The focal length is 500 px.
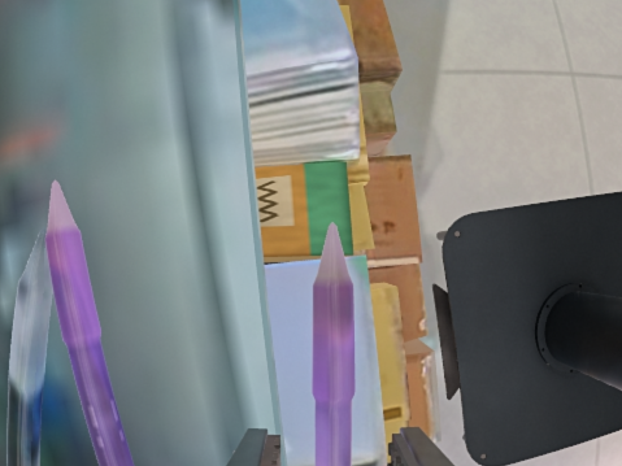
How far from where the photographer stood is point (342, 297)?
12.0cm

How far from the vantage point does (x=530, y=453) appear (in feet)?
2.941

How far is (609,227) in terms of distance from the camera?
3.012 ft

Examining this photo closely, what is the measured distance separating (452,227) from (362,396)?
564mm

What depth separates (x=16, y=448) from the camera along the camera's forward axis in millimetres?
116

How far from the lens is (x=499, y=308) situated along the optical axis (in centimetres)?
90.9

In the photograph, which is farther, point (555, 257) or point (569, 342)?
point (555, 257)

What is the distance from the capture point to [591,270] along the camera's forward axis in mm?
914

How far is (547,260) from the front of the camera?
0.914 m

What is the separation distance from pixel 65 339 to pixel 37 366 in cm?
1.4

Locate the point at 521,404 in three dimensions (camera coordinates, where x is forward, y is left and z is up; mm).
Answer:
(901, -431, -340)

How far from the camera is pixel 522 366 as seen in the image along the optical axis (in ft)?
2.967

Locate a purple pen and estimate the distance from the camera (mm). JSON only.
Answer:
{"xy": [331, 286], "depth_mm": 120}

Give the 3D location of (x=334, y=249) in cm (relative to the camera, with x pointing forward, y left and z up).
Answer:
(12.3, -0.6, -0.4)

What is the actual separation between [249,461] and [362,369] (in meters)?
0.348

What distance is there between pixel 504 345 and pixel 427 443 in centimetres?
90.2

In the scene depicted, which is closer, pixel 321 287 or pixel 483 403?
pixel 321 287
